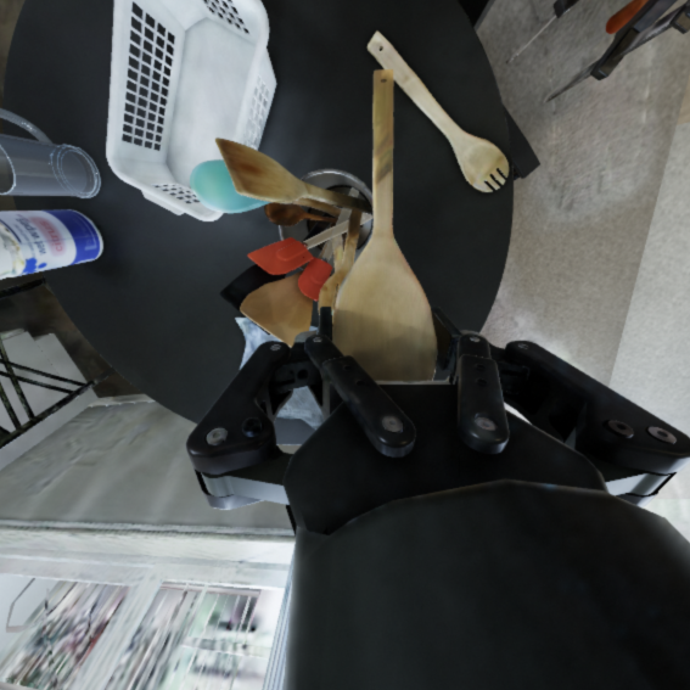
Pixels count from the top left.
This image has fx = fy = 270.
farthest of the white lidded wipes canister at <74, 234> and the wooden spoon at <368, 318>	the white lidded wipes canister
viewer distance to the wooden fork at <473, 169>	45 cm
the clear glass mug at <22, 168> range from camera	38 cm
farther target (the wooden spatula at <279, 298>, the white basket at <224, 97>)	the white basket
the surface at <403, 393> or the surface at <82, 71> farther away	the surface at <82, 71>
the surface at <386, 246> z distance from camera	18 cm
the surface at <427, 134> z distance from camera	44 cm
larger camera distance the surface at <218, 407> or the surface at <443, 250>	the surface at <443, 250>
